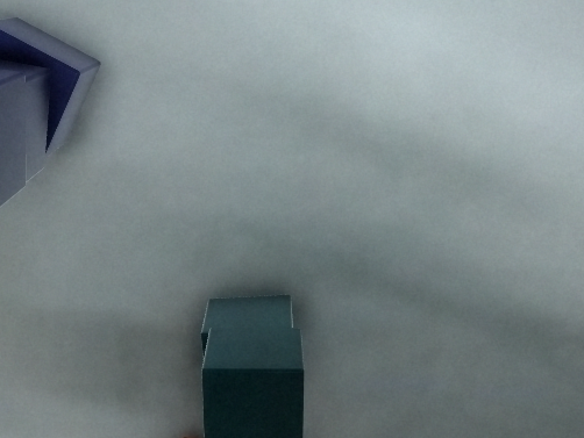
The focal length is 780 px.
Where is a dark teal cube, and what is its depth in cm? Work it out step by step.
Pixel: (268, 394)
Opposite edges: (202, 392), (303, 392)
Size in the image = 303 − 202 = 101 px
Actual size ≈ 2.5 cm
Depth = focal length × actual size / size in the image = 780 × 2.5 / 101 = 19.3 cm
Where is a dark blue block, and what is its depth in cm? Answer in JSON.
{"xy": [77, 77], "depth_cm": 19.2}
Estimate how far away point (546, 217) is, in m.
0.233
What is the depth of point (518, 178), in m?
0.229
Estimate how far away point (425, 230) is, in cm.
23.4
